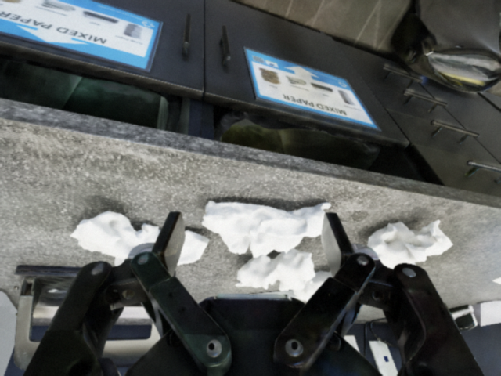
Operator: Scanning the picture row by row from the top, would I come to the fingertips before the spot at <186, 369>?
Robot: yes
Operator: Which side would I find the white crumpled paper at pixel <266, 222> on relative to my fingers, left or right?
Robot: right
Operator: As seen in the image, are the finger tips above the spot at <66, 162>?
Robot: no
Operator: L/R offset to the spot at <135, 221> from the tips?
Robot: 17.8 centimetres to the left
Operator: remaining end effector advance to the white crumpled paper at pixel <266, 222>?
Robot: 16.4 centimetres
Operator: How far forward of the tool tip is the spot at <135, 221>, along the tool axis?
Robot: 20.1 centimetres
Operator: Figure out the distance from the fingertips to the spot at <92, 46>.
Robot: 44.3 centimetres
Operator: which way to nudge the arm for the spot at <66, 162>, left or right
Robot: left
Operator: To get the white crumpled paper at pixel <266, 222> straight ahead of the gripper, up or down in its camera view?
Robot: down
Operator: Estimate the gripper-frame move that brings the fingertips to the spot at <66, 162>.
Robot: 22.0 centimetres to the left, 3.4 centimetres down and 15.7 centimetres forward
